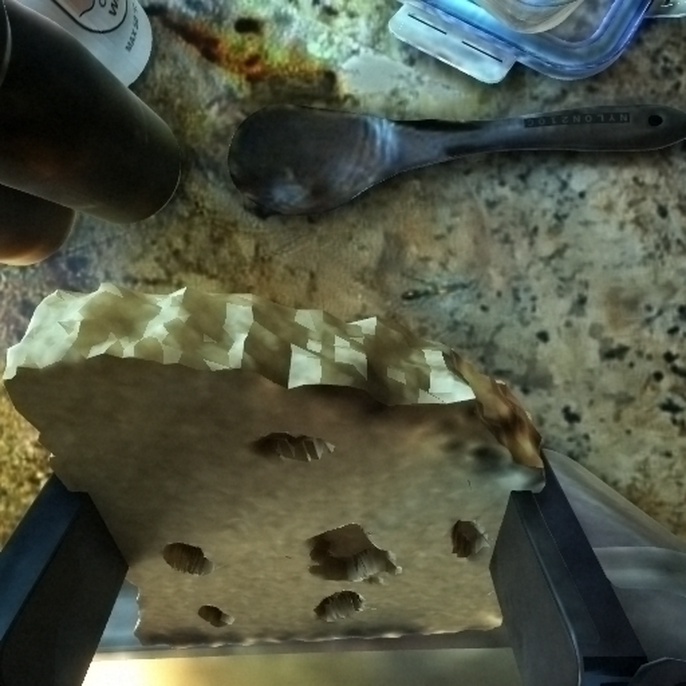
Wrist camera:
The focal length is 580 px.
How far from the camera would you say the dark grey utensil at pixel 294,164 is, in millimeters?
346 millimeters
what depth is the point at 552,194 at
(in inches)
12.9 inches
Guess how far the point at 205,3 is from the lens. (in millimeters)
359 millimeters
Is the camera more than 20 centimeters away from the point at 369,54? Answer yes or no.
yes
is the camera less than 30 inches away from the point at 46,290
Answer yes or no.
yes
